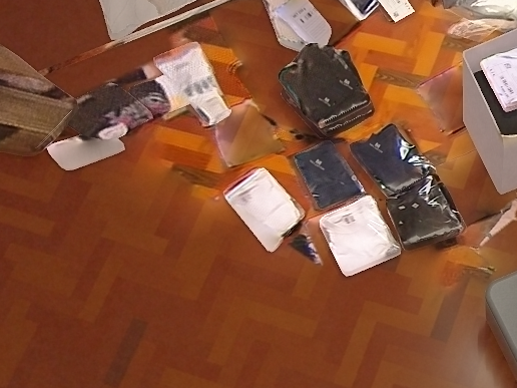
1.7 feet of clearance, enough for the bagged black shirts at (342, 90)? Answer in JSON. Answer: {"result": true}
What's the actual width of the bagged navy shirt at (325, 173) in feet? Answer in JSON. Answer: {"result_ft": 0.6}
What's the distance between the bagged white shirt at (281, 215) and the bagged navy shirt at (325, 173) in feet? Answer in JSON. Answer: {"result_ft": 0.8}
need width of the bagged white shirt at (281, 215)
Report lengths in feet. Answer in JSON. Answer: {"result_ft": 0.7}
